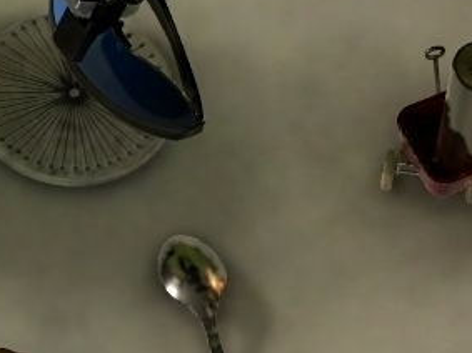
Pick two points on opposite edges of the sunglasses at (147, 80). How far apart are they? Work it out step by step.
Real span ≈ 6.8 cm
Opposite edges: (108, 21), (185, 138)
Apparent span = √((185 - 108)² + (138 - 21)²) = 140 px
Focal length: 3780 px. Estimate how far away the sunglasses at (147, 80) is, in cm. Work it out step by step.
Distance from the camera = focal length · real span / apparent span = 3780 · 6.8 / 140 = 183.6 cm
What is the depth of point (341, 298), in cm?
187.6
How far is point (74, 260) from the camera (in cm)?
188.1
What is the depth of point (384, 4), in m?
1.971
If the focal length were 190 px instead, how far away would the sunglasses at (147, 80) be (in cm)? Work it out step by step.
Distance from the camera = focal length · real span / apparent span = 190 · 6.8 / 140 = 9.2 cm
